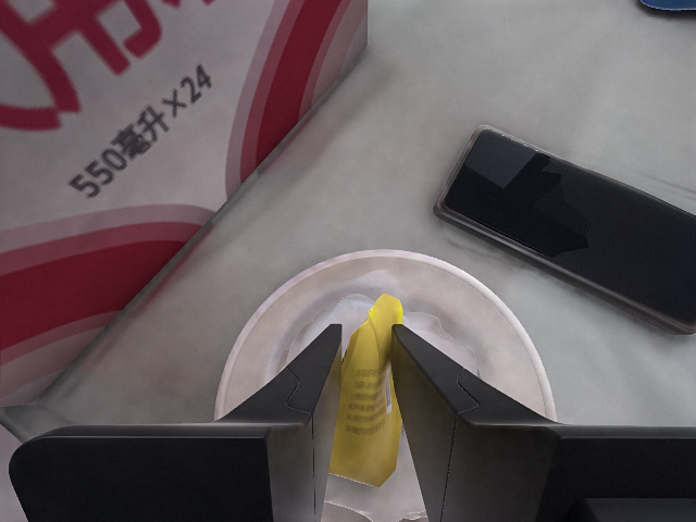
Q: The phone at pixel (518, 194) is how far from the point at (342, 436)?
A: My estimate is 179 mm.
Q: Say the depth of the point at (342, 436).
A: I'd say 106 mm.
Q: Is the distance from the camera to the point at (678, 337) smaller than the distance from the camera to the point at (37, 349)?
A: No
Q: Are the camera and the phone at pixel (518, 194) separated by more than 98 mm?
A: Yes
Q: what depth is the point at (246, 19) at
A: 149 mm or so.
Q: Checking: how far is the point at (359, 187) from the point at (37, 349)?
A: Approximately 198 mm.
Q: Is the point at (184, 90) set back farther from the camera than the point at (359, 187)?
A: No
